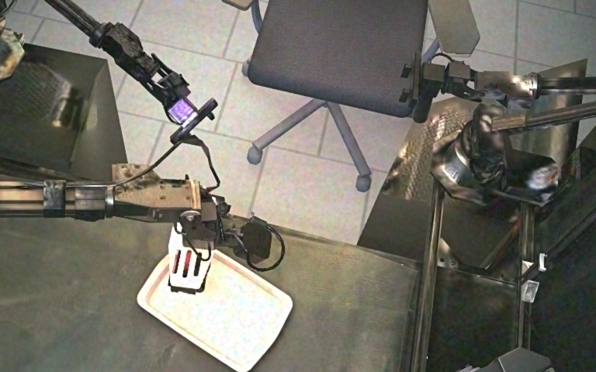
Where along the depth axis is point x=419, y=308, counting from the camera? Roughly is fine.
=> About 114 centimeters from the camera.
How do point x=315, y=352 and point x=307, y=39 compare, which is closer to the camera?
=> It's point x=315, y=352.
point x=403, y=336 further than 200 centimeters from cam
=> No
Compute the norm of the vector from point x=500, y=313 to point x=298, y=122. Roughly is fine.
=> That's roughly 111 centimeters.
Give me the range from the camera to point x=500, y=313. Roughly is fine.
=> I'd say 115 centimeters.
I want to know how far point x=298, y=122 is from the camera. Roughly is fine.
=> 213 centimeters.
